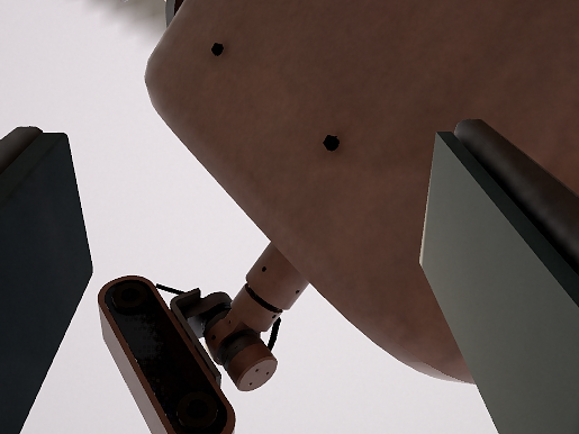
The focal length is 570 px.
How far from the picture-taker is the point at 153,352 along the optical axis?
378 millimetres

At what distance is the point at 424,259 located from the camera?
0.267ft

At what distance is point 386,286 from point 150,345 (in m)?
0.202

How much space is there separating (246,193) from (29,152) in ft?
0.761

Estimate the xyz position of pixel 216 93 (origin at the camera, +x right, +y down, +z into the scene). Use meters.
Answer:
(-0.042, -0.070, 0.327)

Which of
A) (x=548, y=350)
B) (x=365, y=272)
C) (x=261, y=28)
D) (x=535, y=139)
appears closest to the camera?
(x=548, y=350)

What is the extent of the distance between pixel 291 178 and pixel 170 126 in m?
0.121

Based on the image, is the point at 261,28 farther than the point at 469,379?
Yes

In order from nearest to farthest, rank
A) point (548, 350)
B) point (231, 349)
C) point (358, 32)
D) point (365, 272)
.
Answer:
1. point (548, 350)
2. point (365, 272)
3. point (358, 32)
4. point (231, 349)

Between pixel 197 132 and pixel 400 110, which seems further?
pixel 197 132

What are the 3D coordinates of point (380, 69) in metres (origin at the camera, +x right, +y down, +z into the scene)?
(0.041, -0.067, 0.262)

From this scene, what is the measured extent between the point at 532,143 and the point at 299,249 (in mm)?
110

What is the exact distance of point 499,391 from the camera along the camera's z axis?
5.6 cm

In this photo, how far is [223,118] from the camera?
12.55 inches

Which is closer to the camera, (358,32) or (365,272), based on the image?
(365,272)

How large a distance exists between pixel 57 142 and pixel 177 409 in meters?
0.304

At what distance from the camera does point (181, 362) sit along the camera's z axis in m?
0.375

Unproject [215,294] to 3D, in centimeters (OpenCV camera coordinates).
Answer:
(-5.6, 5.8, 43.1)

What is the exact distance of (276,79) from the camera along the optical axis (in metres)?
0.301

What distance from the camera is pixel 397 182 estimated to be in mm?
246

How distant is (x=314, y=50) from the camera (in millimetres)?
289

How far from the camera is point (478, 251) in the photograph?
0.061 meters
